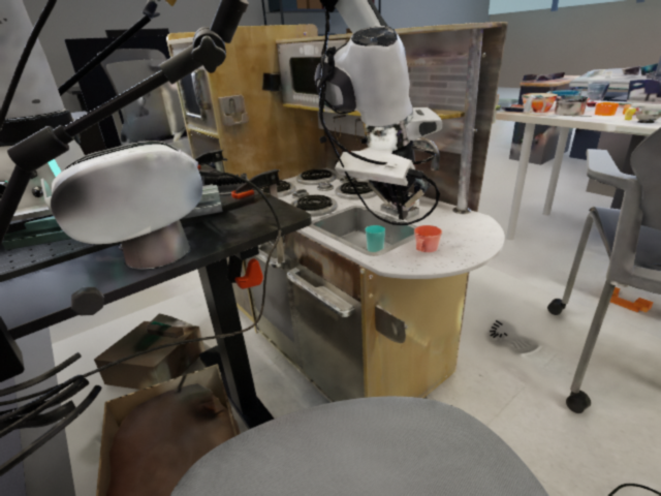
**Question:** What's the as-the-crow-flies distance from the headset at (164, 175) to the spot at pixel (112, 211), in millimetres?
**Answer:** 78

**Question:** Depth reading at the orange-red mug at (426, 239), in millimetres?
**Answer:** 795

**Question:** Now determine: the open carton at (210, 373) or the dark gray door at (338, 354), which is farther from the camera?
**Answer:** dark gray door

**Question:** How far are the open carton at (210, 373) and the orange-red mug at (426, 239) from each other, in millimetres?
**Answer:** 562

